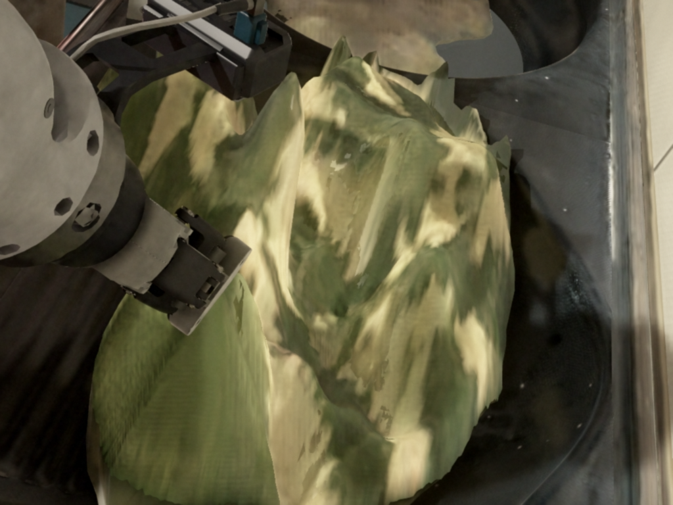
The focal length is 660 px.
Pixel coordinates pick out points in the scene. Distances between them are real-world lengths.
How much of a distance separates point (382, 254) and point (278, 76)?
8.57 inches

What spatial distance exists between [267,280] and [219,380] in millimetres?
93

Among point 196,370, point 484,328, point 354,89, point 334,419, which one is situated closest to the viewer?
point 196,370

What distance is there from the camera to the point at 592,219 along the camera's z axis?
54.0cm

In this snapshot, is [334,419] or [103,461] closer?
[103,461]

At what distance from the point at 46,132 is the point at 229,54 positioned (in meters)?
0.139

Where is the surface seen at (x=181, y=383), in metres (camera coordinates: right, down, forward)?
(-0.087, 0.074, 0.372)

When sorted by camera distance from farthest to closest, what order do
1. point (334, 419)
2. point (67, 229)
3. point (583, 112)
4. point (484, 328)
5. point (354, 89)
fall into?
point (583, 112) → point (354, 89) → point (484, 328) → point (334, 419) → point (67, 229)

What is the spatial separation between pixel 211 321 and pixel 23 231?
183mm

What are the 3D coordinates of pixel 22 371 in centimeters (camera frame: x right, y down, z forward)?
(-20.7, 7.8, 43.6)

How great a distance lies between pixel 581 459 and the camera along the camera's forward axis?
414 mm

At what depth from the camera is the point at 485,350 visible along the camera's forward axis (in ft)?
1.618

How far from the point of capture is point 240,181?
0.459 meters

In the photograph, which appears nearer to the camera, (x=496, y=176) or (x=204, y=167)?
(x=204, y=167)

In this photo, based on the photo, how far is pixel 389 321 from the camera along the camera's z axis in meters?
0.483

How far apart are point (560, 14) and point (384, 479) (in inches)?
25.88

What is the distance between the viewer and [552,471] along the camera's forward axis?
42.4 centimetres

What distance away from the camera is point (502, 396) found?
0.542 metres

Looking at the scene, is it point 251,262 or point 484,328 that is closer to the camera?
point 251,262

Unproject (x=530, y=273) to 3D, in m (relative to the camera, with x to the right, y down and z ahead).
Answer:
(0.161, 0.018, 0.550)

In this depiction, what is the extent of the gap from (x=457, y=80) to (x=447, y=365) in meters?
0.285

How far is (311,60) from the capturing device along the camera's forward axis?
1.994 feet

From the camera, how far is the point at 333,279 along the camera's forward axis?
0.515 m
